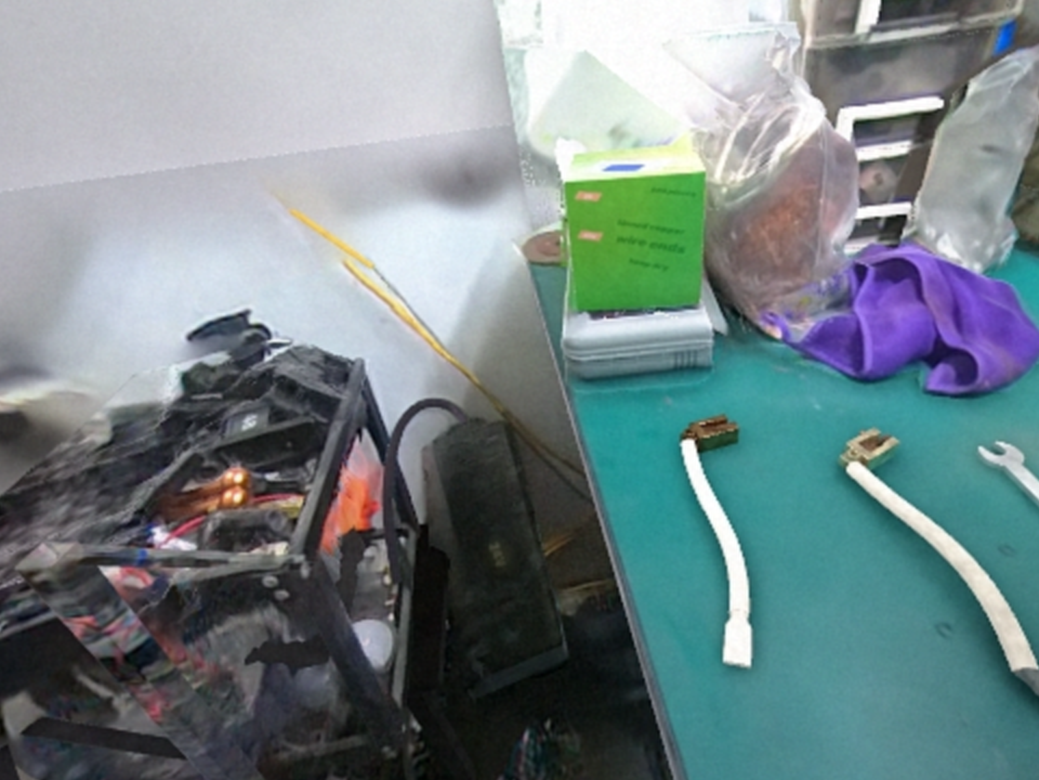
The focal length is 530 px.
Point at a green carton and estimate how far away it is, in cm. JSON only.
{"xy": [650, 261], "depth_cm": 40.1}
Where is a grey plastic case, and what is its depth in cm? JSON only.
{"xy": [594, 360], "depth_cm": 39.8}
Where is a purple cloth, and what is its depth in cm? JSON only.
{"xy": [990, 347], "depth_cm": 38.3}
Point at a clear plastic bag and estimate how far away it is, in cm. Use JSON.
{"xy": [985, 187], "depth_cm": 48.0}
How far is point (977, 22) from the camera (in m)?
0.45
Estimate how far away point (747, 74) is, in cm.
41.5
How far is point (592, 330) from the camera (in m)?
0.40
